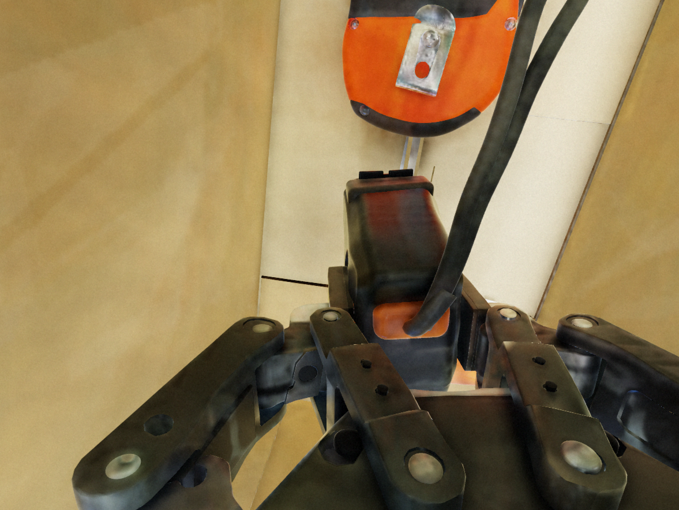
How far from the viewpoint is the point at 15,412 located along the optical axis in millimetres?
107

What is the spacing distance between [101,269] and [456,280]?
100 millimetres

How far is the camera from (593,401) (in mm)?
113

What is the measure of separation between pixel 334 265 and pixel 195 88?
15.8 centimetres

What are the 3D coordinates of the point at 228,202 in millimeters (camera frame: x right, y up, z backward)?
(-55, 26, -222)

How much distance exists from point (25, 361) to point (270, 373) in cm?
5.8

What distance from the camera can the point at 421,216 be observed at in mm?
144

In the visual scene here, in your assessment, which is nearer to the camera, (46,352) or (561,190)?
(46,352)

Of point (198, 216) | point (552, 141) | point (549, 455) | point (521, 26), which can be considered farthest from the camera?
point (552, 141)

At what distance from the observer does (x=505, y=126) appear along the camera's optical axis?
10.0 centimetres

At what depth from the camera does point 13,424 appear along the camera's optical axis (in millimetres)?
107

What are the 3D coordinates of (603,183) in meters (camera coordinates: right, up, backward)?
(0.146, 0.039, -0.243)

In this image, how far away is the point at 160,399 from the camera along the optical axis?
8.7 cm

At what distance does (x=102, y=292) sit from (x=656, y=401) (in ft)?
0.48

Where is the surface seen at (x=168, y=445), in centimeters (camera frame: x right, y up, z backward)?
(-2.9, -3.2, -7.6)

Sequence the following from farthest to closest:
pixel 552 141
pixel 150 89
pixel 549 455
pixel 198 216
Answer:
pixel 552 141 → pixel 198 216 → pixel 150 89 → pixel 549 455

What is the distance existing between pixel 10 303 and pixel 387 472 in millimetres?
89

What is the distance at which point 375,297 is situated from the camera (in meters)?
0.12

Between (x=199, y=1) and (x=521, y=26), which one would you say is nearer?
(x=521, y=26)

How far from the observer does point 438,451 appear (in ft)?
0.23

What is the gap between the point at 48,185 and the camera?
104 millimetres

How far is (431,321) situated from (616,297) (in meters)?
0.14
